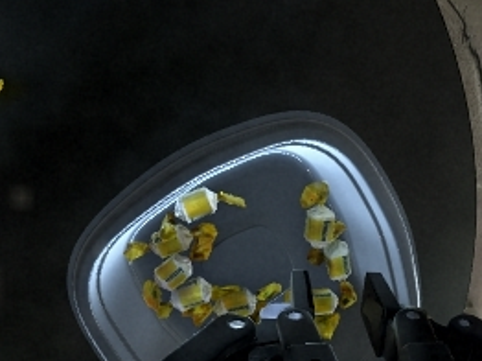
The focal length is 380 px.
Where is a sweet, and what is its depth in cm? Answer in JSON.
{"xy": [319, 216], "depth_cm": 22.1}
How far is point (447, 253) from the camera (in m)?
0.269
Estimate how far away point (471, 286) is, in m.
1.269
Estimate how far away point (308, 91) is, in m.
0.212
